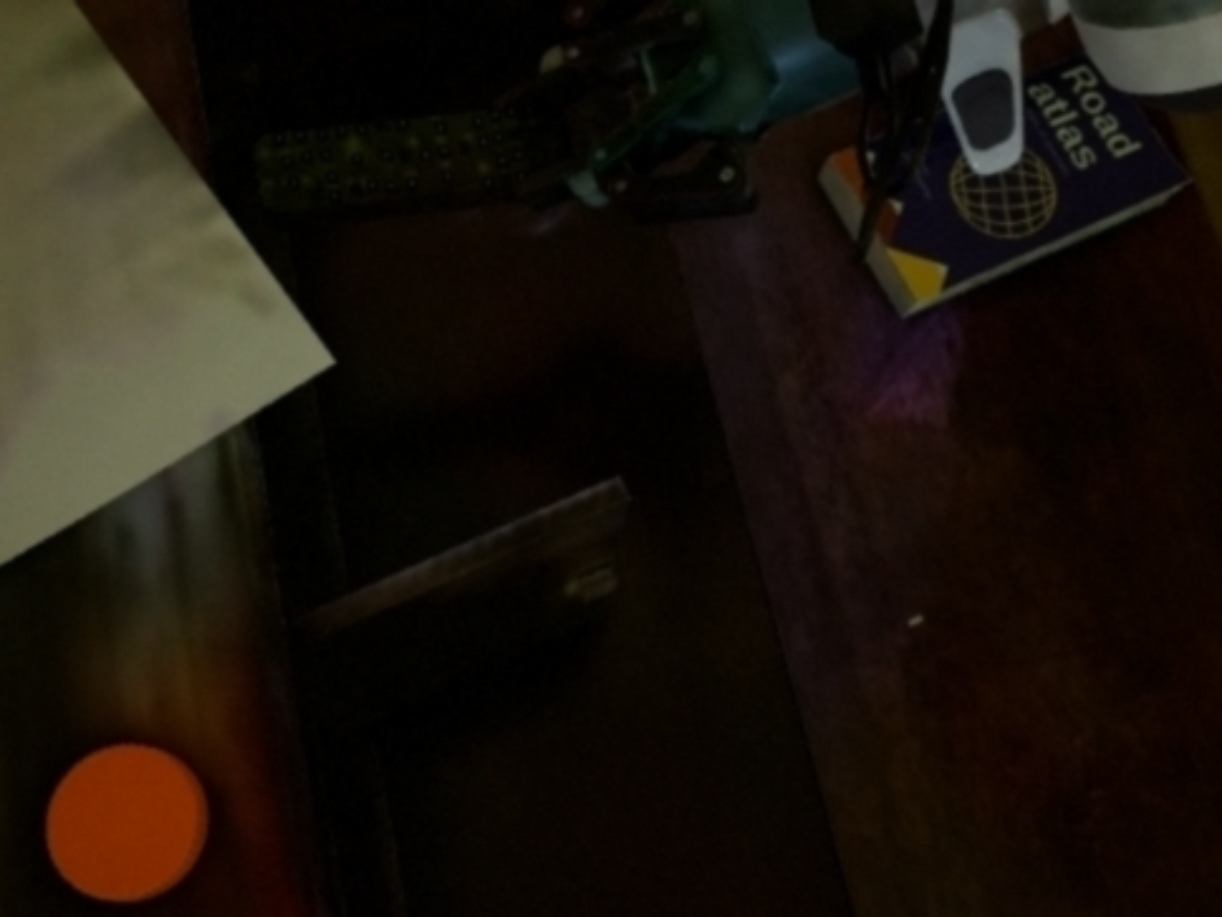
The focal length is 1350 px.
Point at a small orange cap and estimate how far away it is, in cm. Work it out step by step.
Pixel: (109, 829)
Edges: (46, 823), (207, 823)
Apparent span = 207 - 46 = 161 px
Real span ≈ 5.2 cm
Distance = focal length · real span / apparent span = 1350 · 5.2 / 161 = 43.6 cm
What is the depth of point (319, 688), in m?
0.582
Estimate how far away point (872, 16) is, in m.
0.449
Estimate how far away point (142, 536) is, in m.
0.485
